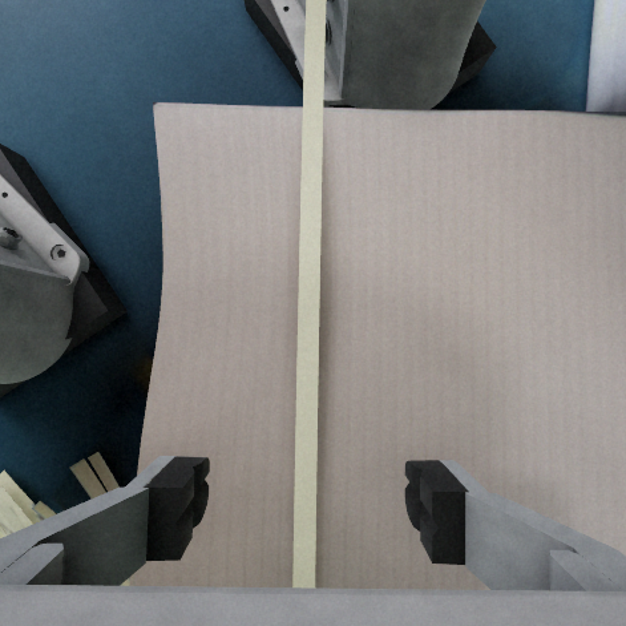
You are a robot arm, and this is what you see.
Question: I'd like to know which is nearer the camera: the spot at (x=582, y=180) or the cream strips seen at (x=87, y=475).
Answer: the spot at (x=582, y=180)

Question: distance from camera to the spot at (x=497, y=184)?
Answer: 122 millimeters

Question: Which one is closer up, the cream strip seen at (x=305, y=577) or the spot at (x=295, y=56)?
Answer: the cream strip seen at (x=305, y=577)

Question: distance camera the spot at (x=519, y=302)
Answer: 122 millimeters

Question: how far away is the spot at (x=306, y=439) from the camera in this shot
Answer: 113 millimeters

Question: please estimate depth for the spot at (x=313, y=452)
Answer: 112 millimeters

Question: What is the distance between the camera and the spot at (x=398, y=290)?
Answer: 122 millimeters

